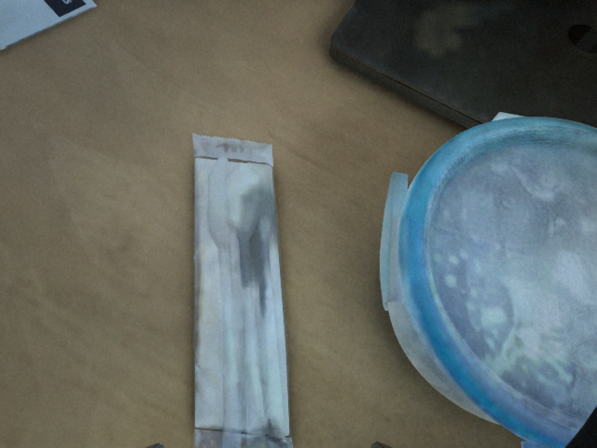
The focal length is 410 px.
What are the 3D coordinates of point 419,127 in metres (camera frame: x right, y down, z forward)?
(0.090, -0.072, 0.305)

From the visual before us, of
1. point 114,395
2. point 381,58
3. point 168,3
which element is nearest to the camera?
point 114,395

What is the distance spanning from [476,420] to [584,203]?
0.13m

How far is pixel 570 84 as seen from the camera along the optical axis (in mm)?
313

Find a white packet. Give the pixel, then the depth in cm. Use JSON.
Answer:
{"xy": [229, 402], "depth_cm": 21.2}

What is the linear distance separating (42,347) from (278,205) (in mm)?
154

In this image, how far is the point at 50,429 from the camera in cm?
20.6

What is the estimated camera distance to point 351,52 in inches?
11.79

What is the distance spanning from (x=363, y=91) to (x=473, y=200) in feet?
0.49

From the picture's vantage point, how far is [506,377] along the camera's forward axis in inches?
6.54

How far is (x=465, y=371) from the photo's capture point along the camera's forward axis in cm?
15.6

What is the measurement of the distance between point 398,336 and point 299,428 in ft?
0.24

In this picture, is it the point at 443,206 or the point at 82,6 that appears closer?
the point at 443,206

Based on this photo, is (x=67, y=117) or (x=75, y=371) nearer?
(x=75, y=371)

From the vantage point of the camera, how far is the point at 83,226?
246 mm

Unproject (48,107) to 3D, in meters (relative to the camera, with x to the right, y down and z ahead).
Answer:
(-0.167, -0.078, 0.274)

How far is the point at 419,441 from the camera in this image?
0.22m

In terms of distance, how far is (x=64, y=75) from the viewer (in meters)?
0.28
